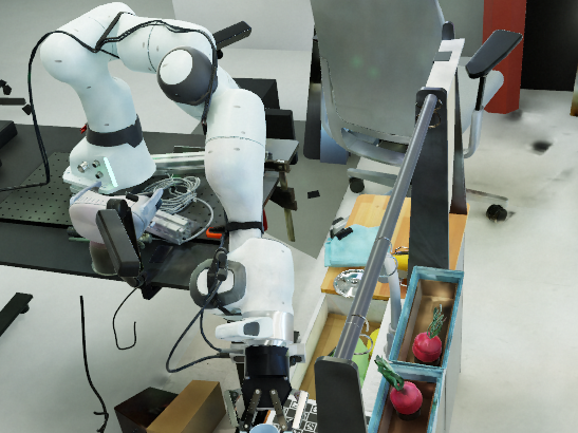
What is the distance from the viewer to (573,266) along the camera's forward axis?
255.5 cm

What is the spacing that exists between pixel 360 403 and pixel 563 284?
1.82 meters

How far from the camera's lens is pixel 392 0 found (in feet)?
6.80

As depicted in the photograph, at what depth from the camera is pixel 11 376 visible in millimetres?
2402

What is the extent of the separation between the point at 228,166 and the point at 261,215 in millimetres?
140

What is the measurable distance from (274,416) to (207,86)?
0.61 metres

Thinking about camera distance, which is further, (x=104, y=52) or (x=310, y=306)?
(x=310, y=306)

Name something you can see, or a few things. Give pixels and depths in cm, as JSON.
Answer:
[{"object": "red radish", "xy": [423, 345], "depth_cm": 132.5}]

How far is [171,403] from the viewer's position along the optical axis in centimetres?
205.8

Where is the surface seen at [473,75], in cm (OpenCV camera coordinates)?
(52.2, -39.9, 212.0)

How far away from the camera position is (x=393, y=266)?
1426mm

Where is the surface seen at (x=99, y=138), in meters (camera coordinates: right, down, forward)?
(-0.424, -0.174, 1.666)

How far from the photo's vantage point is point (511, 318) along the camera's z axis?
238.3cm

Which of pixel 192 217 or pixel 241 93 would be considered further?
pixel 192 217

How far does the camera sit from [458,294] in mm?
1430

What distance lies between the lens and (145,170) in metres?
1.74

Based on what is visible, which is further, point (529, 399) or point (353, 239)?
point (529, 399)

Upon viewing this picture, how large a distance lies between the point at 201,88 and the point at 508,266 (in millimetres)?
1601
